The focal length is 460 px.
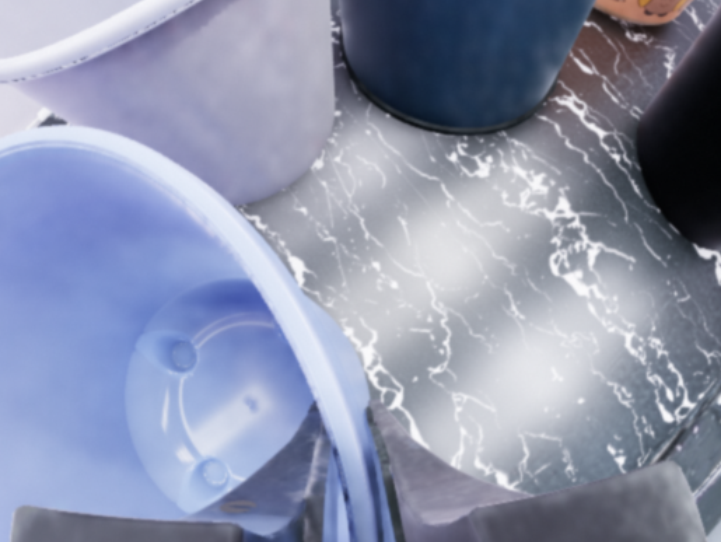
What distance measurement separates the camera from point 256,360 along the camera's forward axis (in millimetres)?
363

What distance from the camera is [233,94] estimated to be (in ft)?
0.76

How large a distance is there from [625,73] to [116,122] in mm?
496

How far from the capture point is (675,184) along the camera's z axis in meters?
0.34

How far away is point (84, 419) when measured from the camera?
283 mm

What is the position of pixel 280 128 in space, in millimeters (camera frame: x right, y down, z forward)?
(-55, -99, 304)

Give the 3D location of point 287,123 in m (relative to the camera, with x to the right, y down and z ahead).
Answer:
(-0.051, -0.103, 0.307)

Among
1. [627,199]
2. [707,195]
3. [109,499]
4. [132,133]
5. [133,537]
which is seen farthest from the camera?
[627,199]

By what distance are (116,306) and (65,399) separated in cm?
7.9

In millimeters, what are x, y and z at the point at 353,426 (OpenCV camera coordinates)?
(-1, 34, 97)

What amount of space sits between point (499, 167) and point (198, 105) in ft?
0.92

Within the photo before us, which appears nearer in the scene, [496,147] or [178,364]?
[178,364]

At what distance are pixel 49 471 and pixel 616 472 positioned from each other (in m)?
0.46

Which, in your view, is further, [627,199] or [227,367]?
[627,199]

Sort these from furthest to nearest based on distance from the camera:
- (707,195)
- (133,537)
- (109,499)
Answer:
(707,195) → (109,499) → (133,537)

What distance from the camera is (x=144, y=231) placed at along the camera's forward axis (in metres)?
0.22

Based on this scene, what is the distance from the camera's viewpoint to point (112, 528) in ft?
0.09

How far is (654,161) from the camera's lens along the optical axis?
0.37 m

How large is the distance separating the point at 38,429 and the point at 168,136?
0.21 meters

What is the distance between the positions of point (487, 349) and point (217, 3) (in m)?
0.32

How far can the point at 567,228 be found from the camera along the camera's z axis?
39.1 cm

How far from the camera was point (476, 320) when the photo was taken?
0.38 meters
